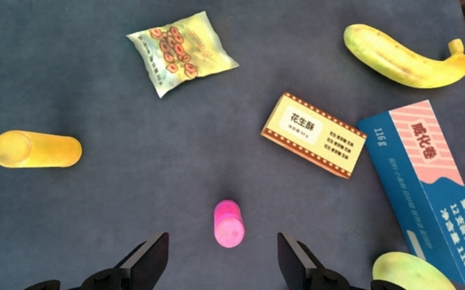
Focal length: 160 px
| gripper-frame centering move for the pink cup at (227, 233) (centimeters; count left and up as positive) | -0.1, -1.1 |
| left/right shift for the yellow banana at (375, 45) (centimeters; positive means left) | -19.5 |
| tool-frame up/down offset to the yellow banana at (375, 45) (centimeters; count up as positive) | +20.7 |
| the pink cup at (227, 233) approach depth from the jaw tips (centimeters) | 4.3 |
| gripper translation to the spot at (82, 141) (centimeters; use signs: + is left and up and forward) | +18.0, +8.0, +8.4 |
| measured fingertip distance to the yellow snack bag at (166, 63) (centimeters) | 20.8 |
